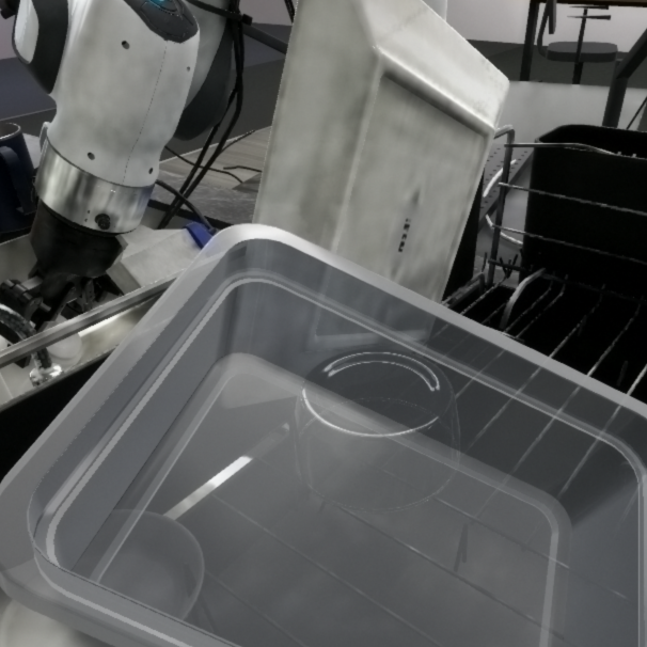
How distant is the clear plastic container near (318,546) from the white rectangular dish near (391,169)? 166 mm
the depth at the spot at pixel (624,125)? 1348 mm
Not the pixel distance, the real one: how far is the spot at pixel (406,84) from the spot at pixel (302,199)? 67 mm
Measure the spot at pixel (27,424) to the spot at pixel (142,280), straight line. 328 mm
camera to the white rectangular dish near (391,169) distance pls 276 mm
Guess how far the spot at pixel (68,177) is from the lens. 508 mm
